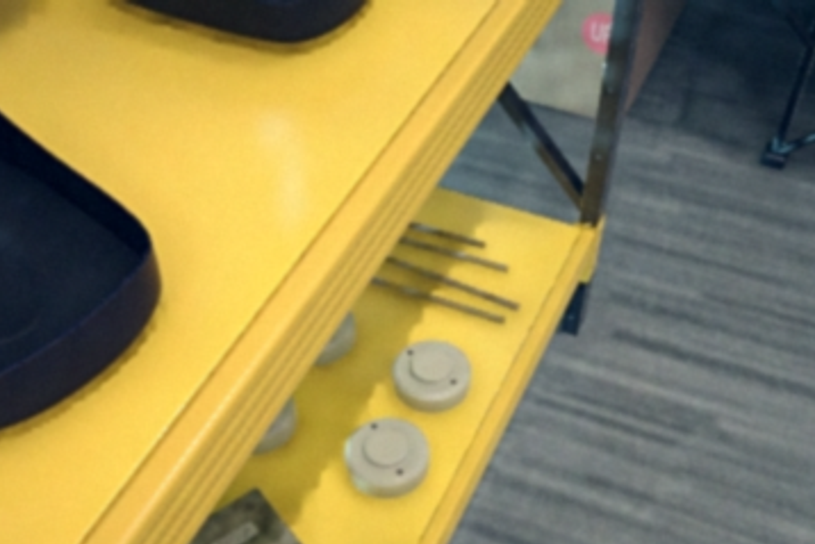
Is the round grey disc at <445, 378> small enough across to fit a 200 mm opening? Answer yes or no.
yes

For this image, determine the depth of the round grey disc at <445, 378>. Give it in mm.
1133 mm

